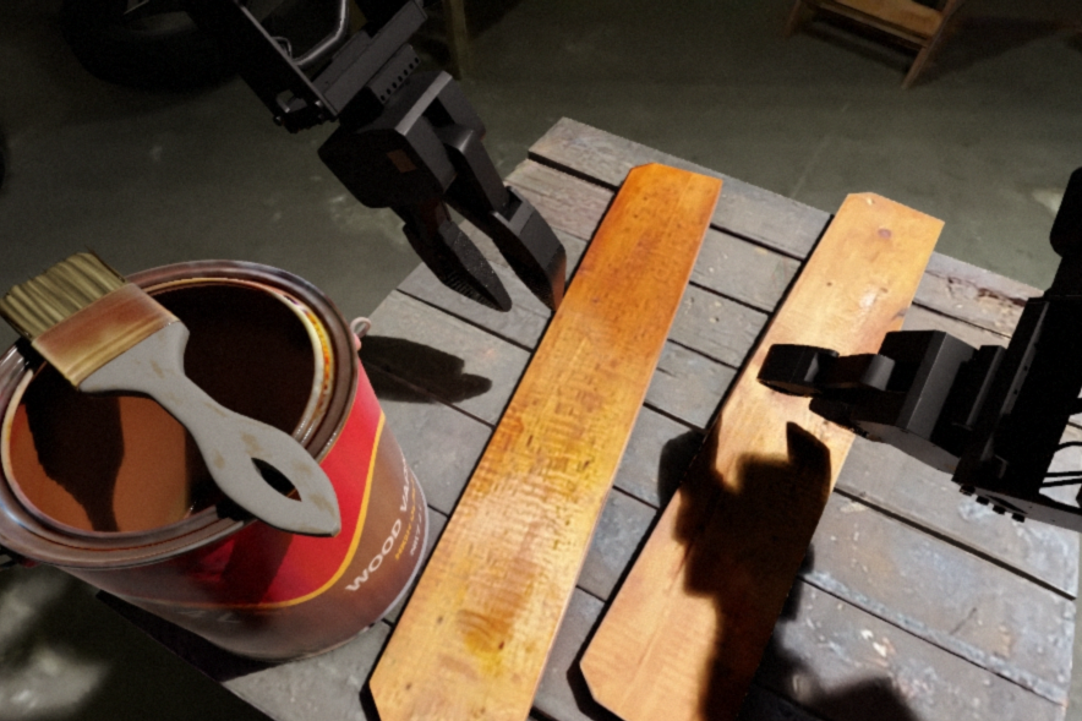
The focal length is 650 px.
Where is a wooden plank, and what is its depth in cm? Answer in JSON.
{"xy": [480, 706], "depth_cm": 39.6}
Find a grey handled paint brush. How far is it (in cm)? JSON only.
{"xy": [131, 339], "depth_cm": 30.6}
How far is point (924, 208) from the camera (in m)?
1.97
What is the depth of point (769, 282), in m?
0.64
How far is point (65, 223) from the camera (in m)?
1.72
